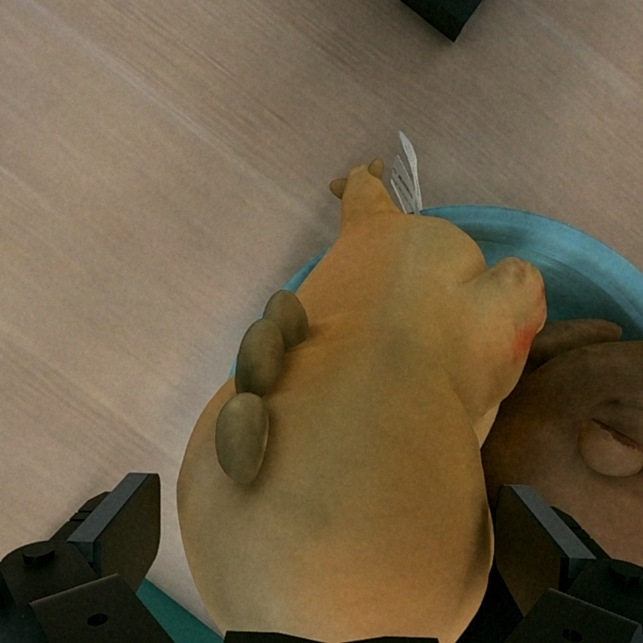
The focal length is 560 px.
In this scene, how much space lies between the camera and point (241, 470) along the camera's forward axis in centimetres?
12.2

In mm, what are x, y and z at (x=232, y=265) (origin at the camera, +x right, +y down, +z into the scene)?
(-56, -35, 351)

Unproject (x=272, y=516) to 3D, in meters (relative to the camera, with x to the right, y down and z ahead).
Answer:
(-0.011, 0.042, 0.121)

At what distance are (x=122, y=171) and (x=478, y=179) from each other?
0.221 metres

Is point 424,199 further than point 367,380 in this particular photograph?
Yes

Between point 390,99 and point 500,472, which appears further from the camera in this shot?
point 390,99

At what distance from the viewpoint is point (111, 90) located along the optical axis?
340mm

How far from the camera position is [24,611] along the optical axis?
0.267ft

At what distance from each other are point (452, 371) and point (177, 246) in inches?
9.17

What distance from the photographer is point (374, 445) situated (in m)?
0.124

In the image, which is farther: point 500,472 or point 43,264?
point 43,264

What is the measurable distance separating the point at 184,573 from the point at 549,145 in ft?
1.194

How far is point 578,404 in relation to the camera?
0.669 ft

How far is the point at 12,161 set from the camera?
34.5 cm

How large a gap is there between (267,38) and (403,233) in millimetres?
202

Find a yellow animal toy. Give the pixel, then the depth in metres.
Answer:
(385,490), 0.121 metres

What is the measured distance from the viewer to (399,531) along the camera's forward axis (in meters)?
0.120

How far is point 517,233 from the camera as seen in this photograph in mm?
259
